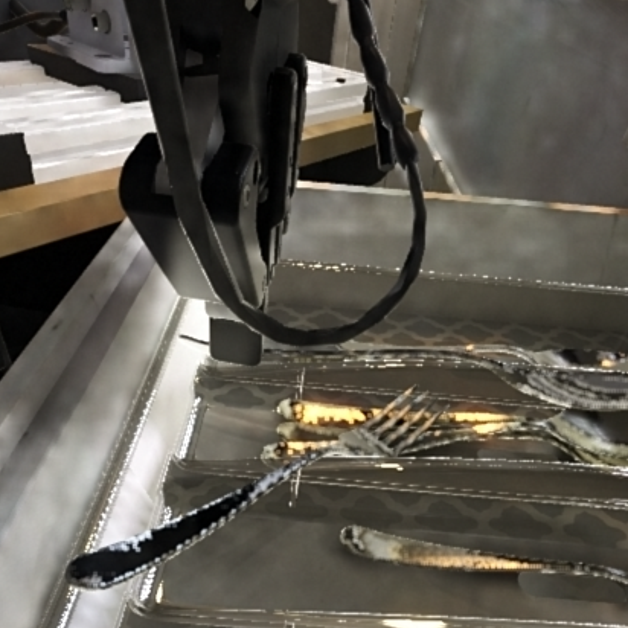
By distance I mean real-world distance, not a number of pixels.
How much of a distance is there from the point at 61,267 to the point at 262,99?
0.979 feet

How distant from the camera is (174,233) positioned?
12.3 centimetres

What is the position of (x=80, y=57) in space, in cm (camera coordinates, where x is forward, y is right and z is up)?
(48.9, -21.8, 23.2)

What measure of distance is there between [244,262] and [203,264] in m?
0.029

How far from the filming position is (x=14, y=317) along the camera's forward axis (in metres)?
1.092

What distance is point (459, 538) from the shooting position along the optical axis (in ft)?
0.650

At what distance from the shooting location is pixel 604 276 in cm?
34.0

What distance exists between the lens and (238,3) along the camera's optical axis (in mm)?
118

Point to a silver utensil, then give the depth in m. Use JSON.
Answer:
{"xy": [615, 390], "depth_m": 0.181}

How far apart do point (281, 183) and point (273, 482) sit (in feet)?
0.321

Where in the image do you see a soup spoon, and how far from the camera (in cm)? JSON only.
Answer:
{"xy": [302, 435], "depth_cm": 23.5}

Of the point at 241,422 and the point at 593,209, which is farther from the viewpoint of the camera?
the point at 593,209

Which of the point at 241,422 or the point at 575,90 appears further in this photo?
the point at 575,90

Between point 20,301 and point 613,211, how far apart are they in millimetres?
396

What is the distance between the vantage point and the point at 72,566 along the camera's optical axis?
4.84 inches

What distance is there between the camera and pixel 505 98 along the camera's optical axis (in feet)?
1.925

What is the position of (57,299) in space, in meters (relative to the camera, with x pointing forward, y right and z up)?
(0.386, -0.200, 0.010)

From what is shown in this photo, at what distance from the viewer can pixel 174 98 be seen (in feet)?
0.243

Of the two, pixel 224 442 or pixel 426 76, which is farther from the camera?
pixel 426 76
